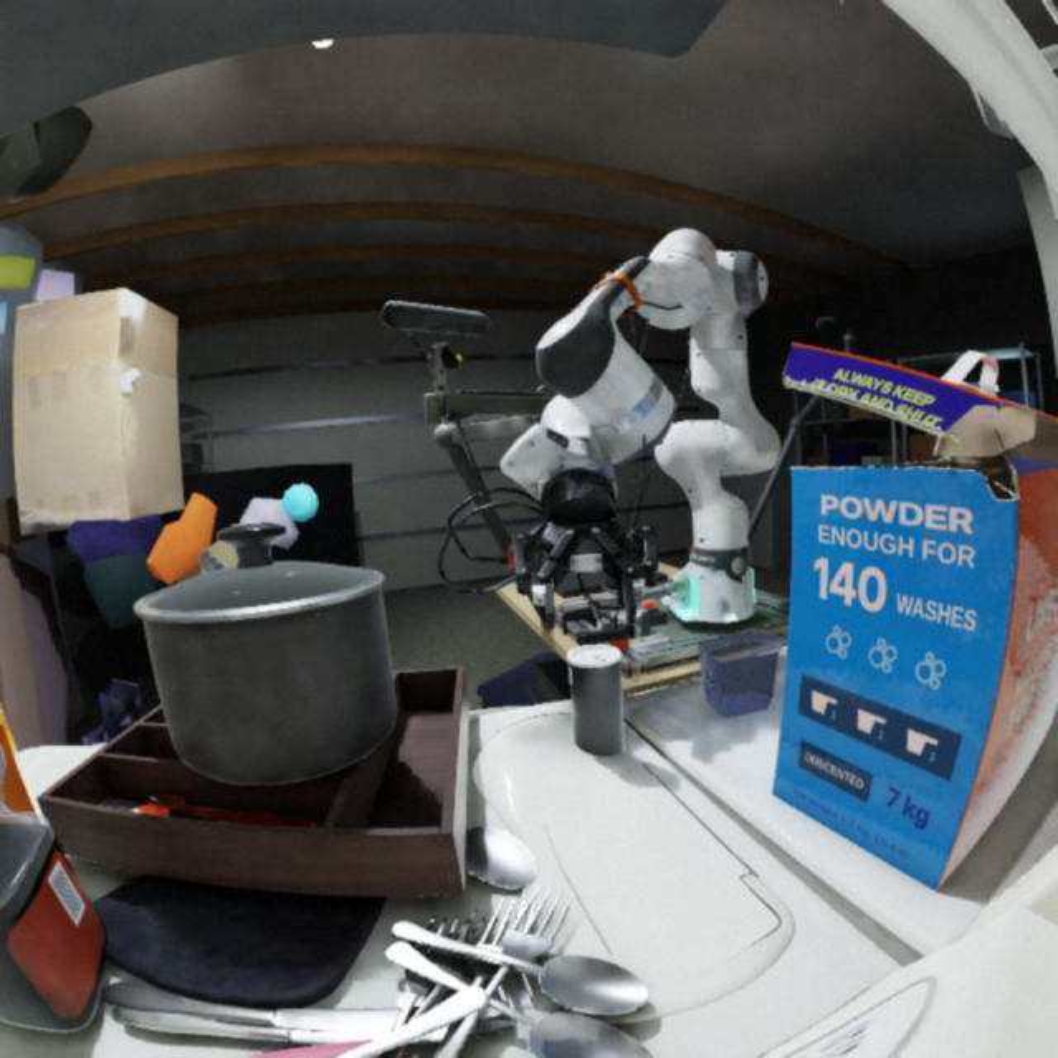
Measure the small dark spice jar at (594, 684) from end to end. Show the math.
True span ≈ 9.3 cm
Endpoints: (593, 644), (598, 755)
Span in the image = √((598 − 593)² + (755 − 644)²) = 111 px
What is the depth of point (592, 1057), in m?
0.155
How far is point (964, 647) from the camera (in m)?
0.211
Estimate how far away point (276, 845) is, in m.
0.246
